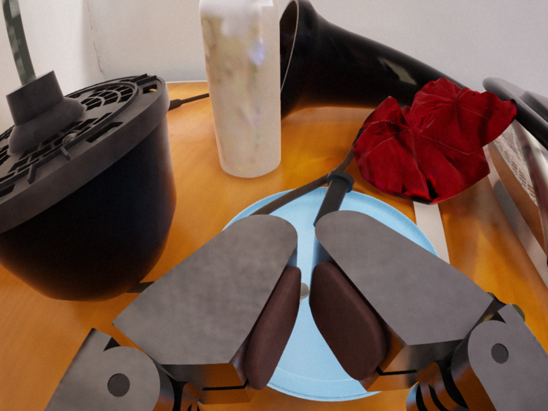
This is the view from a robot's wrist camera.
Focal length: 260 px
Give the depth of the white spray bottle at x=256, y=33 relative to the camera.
125 millimeters.
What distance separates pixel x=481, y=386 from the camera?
30 millimeters.
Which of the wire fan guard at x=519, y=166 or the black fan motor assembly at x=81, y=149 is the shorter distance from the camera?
The black fan motor assembly.
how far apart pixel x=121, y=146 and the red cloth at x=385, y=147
160 millimeters.
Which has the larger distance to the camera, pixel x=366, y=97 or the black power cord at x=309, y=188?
Pixel x=366, y=97.
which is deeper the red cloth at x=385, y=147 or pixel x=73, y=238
The red cloth at x=385, y=147.
